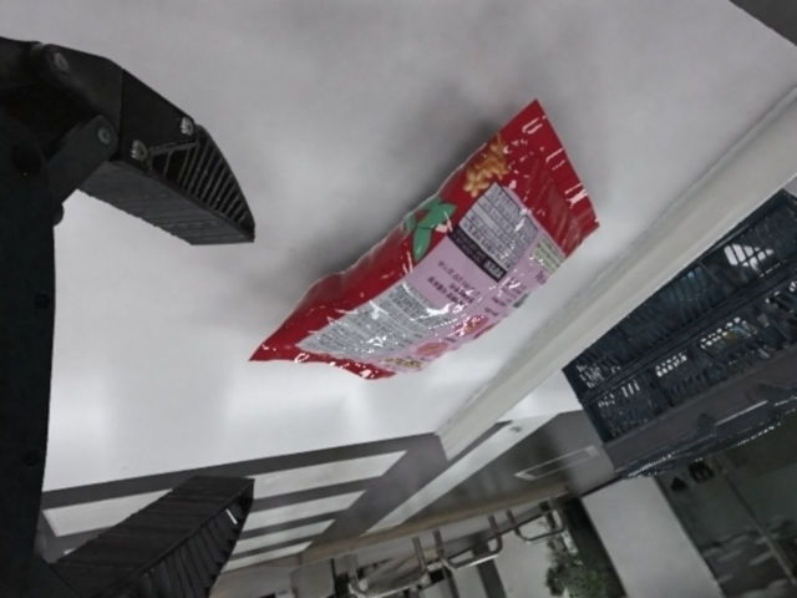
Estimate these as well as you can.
[request] alignment move for the red snack bag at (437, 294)?
(A) 8 cm to the left, then 3 cm down (B) 8 cm to the left, then 3 cm up (C) 8 cm to the right, then 3 cm up (D) 8 cm to the right, then 3 cm down
[reply] C
[request] What is the depth gap between the gripper fingertips and the red snack bag, along the approach direction only?
(A) 17 cm (B) 8 cm
[reply] B
[request] Should the end effector go left or right so it's aligned with the spot at (575, 216)?
(A) left (B) right
[reply] B
[request] How far ahead, along the approach direction, is the spot at (309, 389) from the gripper fingers?
(A) 15 cm (B) 27 cm (C) 46 cm
[reply] B
[request] To line the hand up with the spot at (173, 374), how far left or right, and how far up or down?
(A) 15 cm to the right, then 2 cm up (B) 15 cm to the left, then 2 cm down (C) 15 cm to the right, then 2 cm down (D) 15 cm to the left, then 2 cm up
[reply] B
[request] Please tell me how far I should go up or down in the tool frame to center on the spot at (309, 389).
(A) 4 cm up (B) 4 cm down
[reply] B
[request] Would a 20 cm advance of the TCP along its approach vector fall short of the spot at (173, 374)?
(A) Yes (B) No
[reply] B
[request] What up/down adjustment of the end effector, in its own frame, centers it on the spot at (575, 216)?
(A) 9 cm up (B) 9 cm down
[reply] A
